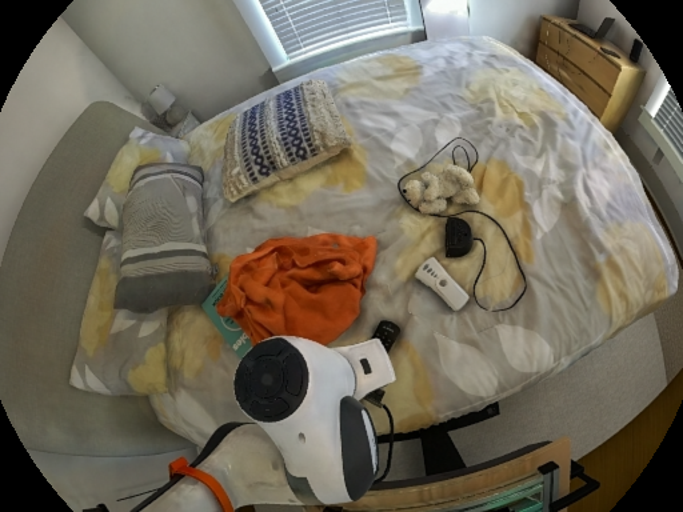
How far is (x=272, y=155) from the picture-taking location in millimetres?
750

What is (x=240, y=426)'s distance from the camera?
21.9 cm

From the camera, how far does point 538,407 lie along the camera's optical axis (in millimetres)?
802

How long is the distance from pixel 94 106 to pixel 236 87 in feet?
3.232

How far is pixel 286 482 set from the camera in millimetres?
154

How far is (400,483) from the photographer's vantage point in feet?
1.311

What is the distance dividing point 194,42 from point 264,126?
1122 mm

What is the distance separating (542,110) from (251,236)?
1.138 metres

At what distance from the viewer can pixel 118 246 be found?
0.706m

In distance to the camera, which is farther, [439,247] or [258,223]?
[258,223]

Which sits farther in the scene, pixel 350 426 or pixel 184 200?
pixel 184 200

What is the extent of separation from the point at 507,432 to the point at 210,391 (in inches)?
49.01

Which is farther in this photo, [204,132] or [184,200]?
[204,132]

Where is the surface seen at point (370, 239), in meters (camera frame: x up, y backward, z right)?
(0.040, -0.602, 0.068)

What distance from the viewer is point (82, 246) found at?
25.26 inches

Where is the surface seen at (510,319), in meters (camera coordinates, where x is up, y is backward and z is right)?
(-0.140, -0.468, 0.373)

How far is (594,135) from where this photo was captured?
1.725 ft
